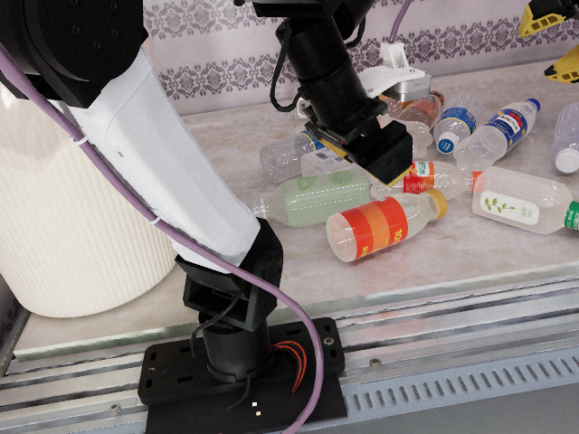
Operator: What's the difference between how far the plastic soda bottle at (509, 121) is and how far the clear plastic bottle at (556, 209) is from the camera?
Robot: 19.6 cm.
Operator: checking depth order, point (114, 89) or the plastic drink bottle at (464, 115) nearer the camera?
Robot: Point (114, 89).
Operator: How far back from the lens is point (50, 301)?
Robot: 61.7 cm.
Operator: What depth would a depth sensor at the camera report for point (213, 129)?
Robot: 110.1 cm.
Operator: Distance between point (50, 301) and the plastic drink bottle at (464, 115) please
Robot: 66.5 cm.
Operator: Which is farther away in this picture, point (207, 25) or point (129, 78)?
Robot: Point (207, 25).
